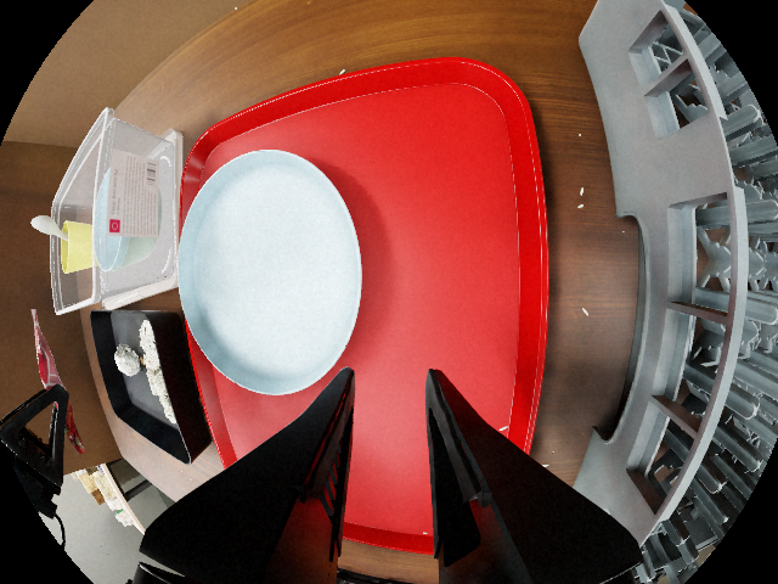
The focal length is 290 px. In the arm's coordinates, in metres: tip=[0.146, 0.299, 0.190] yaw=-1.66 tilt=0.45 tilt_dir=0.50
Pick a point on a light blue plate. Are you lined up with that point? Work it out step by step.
Light blue plate: at (252, 284)
Spot straight below the gripper: (426, 324)
Gap right in the image ≈ -0.139 m
Gap up in the image ≈ 0.021 m
Image right, in the arm's axes = (cos(yaw), sin(yaw)) = (cos(-1.66), sin(-1.66)) = (-0.089, -0.996)
Image up, in the arm's axes = (-sin(yaw), cos(yaw)) = (0.996, -0.089)
Move = gap right × image right + gap up × image up = -0.139 × (-0.089, -0.996) + 0.021 × (0.996, -0.089) = (0.033, 0.137) m
Goal = tip + move = (0.146, 0.299) + (0.033, 0.137) = (0.179, 0.436) m
Distance to move = √(0.033² + 0.137²) = 0.141 m
Lined up (within 0.02 m)? 0.141 ≥ 0.02, so no
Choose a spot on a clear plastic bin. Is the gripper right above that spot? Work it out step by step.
Clear plastic bin: at (140, 178)
Spot straight below the gripper: (426, 324)
Gap right in the image ≈ -0.257 m
Gap up in the image ≈ 0.124 m
Image right, in the arm's axes = (cos(yaw), sin(yaw)) = (cos(-1.66), sin(-1.66)) = (-0.089, -0.996)
Image up, in the arm's axes = (-sin(yaw), cos(yaw)) = (0.996, -0.089)
Move = gap right × image right + gap up × image up = -0.257 × (-0.089, -0.996) + 0.124 × (0.996, -0.089) = (0.146, 0.245) m
Goal = tip + move = (0.146, 0.299) + (0.146, 0.245) = (0.292, 0.544) m
Distance to move = √(0.146² + 0.245²) = 0.285 m
Lined up (within 0.02 m)? 0.285 ≥ 0.02, so no
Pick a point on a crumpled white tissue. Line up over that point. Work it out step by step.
Crumpled white tissue: at (123, 361)
Spot straight below the gripper: (426, 324)
Gap right in the image ≈ -0.401 m
Gap up in the image ≈ -0.094 m
Image right, in the arm's axes = (cos(yaw), sin(yaw)) = (cos(-1.66), sin(-1.66)) = (-0.089, -0.996)
Image up, in the arm's axes = (-sin(yaw), cos(yaw)) = (0.996, -0.089)
Move = gap right × image right + gap up × image up = -0.401 × (-0.089, -0.996) + (-0.094) × (0.996, -0.089) = (-0.058, 0.408) m
Goal = tip + move = (0.146, 0.299) + (-0.058, 0.408) = (0.088, 0.707) m
Distance to move = √((-0.058)² + 0.408²) = 0.412 m
Lined up before moving (within 0.02 m)? 0.412 ≥ 0.02, so no
